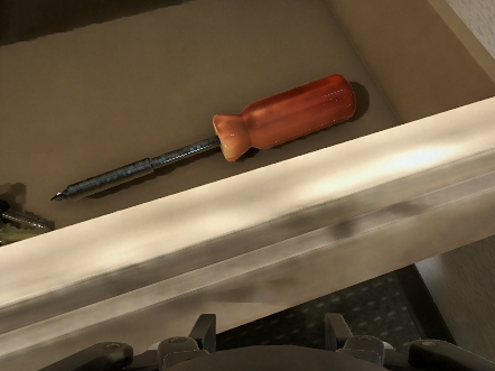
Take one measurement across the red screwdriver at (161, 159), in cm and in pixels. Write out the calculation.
Physical size: about 18.7 cm
Edge pixels: (51, 199), (353, 92)
Size in pixels = sqrt((353 - 51)^2 + (199 - 92)^2) = 320 px
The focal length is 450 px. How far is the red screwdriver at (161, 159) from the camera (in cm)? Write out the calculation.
Depth = focal length * physical size / size in pixels = 450 * 18.7 / 320 = 26.3 cm
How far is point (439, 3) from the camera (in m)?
0.223
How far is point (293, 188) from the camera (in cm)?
14.5
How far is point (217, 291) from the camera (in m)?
0.185
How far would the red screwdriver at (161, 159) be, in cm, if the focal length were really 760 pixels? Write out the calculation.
Depth = focal length * physical size / size in pixels = 760 * 18.7 / 320 = 44.4 cm
